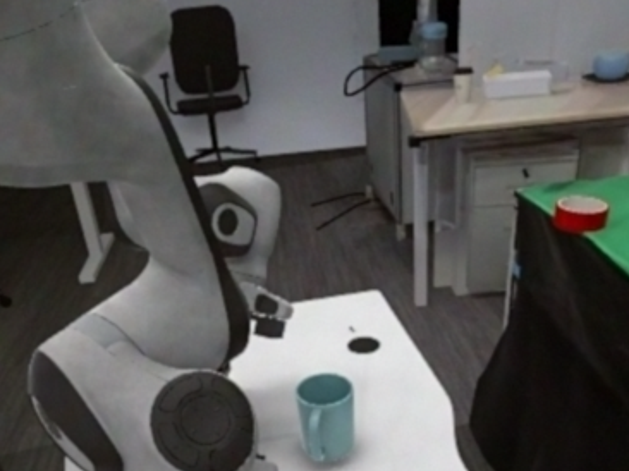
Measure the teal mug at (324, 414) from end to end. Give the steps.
Physical span ≈ 11.7 cm
Opposite edges: (323, 373), (327, 460)
Apparent span = √((327 − 323)² + (460 − 373)²) = 87 px
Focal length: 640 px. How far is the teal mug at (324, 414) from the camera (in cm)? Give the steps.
Distance from the camera = focal length × physical span ÷ apparent span = 640 × 11.7 ÷ 87 = 86.1 cm
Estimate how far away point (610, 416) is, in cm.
117.5
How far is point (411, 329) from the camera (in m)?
2.536
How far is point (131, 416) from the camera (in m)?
0.409
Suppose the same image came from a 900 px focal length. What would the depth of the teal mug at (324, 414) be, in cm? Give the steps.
Distance from the camera = focal length × physical span ÷ apparent span = 900 × 11.7 ÷ 87 = 121.0 cm
